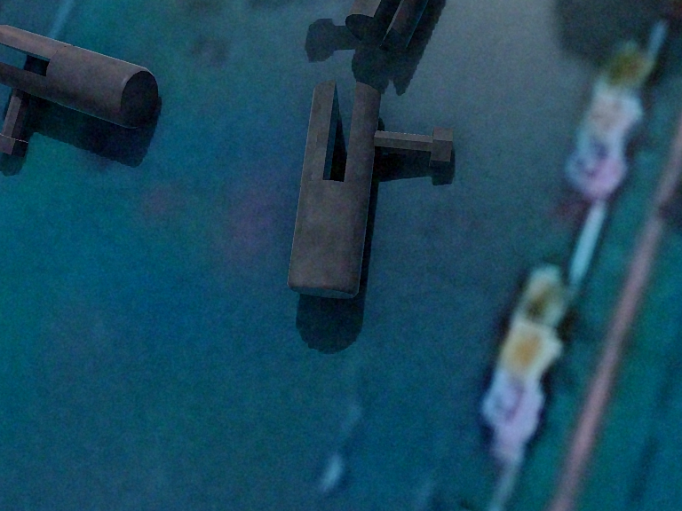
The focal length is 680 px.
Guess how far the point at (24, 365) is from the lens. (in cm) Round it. Roughly 24 centimeters
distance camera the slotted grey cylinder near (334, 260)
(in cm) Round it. Roughly 20 centimeters
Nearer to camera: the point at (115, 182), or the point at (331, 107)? The point at (331, 107)
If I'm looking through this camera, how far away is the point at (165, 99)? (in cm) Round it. Roughly 25 centimeters
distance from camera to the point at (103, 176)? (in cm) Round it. Roughly 25 centimeters
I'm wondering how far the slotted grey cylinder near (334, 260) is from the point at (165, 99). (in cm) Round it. Roughly 10 centimeters
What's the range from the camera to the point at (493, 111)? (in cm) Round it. Roughly 22 centimeters
